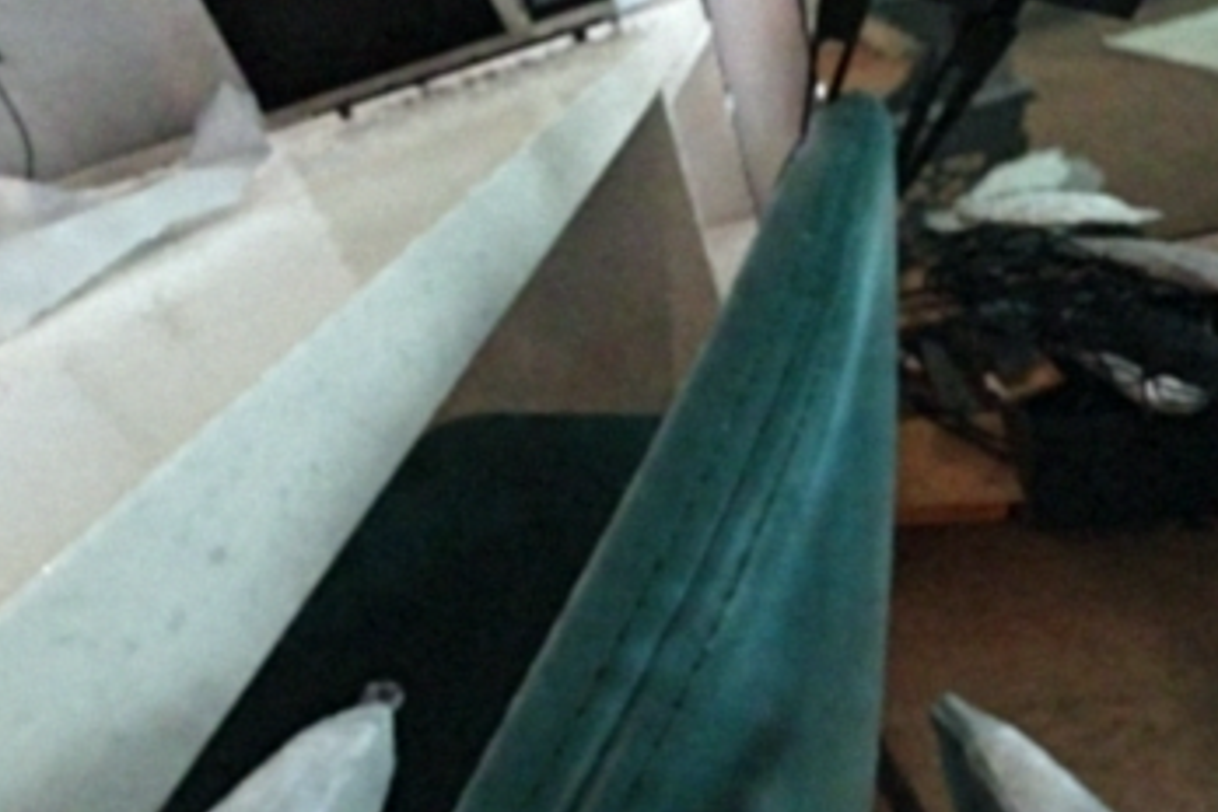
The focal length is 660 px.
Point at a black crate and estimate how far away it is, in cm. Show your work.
Location: (1125, 456)
Edges: (1120, 203), (1120, 525)
Size in pixels = 525 − 203 = 322 px
Physical size ≈ 47.7 cm
Depth = focal length × physical size / size in pixels = 660 × 47.7 / 322 = 97.8 cm
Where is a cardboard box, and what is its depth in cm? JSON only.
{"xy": [946, 463], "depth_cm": 94.9}
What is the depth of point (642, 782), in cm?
7.5
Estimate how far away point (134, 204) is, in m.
0.35
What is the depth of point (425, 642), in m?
0.35
